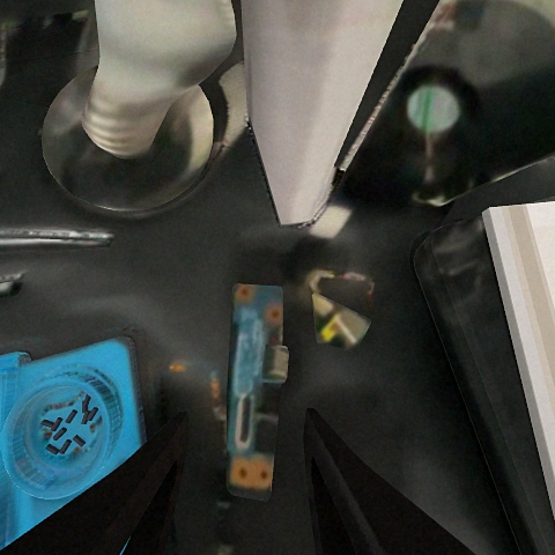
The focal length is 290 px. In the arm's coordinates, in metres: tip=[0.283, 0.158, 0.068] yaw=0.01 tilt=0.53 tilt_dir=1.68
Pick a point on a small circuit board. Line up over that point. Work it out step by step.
Small circuit board: at (252, 347)
Where the gripper would land: (248, 418)
Gap right in the image ≈ 0.000 m
Gap up in the image ≈ 0.027 m
Image right, in the arm's axes = (cos(yaw), sin(yaw)) = (cos(0.01), sin(0.01)) = (1.000, 0.010)
Image up, in the arm's axes = (-sin(yaw), cos(yaw)) = (-0.010, 1.000)
Move = gap right × image right + gap up × image up = 0.000 × (1.000, 0.010) + 0.027 × (-0.010, 1.000) = (0.000, 0.027) m
Target = tip + move = (0.283, 0.158) + (0.000, 0.027) = (0.283, 0.185) m
Distance to move = √(0.000² + 0.027²) = 0.027 m
Lined up to begin with (within 0.02 m)? 0.027 ≥ 0.02, so no
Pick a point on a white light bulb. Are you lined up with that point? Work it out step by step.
White light bulb: at (186, 51)
Where the gripper would land: (248, 418)
Gap right in the image ≈ -0.026 m
Gap up in the image ≈ 0.129 m
Image right, in the arm's axes = (cos(yaw), sin(yaw)) = (cos(0.01), sin(0.01)) = (1.000, 0.010)
Image up, in the arm's axes = (-sin(yaw), cos(yaw)) = (-0.010, 1.000)
Move = gap right × image right + gap up × image up = -0.026 × (1.000, 0.010) + 0.129 × (-0.010, 1.000) = (-0.027, 0.129) m
Target = tip + move = (0.283, 0.158) + (-0.027, 0.129) = (0.256, 0.287) m
Distance to move = √((-0.027)² + 0.129²) = 0.132 m
Lined up (within 0.02 m)? 0.132 ≥ 0.02, so no
